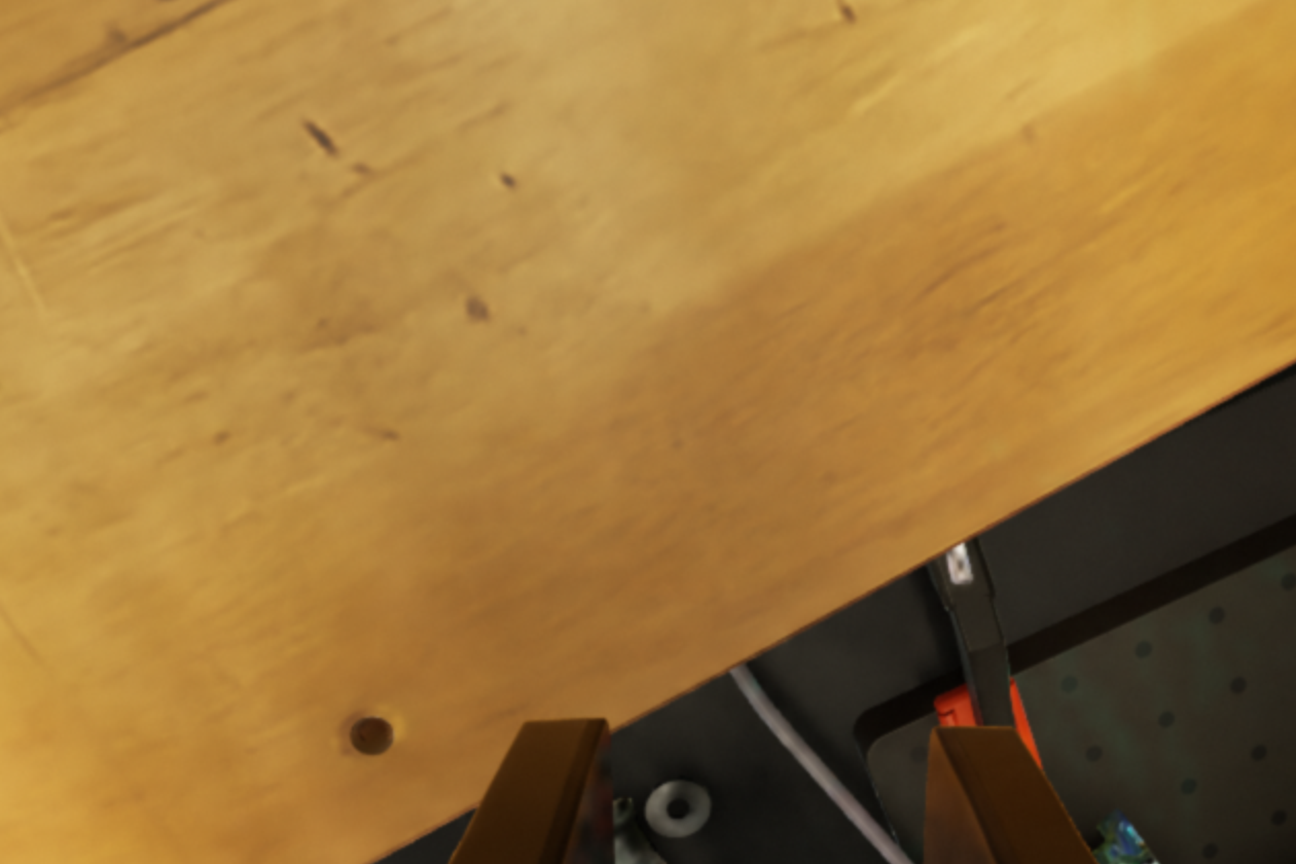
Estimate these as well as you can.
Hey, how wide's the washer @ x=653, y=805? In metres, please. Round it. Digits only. 0.02
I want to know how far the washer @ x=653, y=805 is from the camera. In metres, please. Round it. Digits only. 0.32
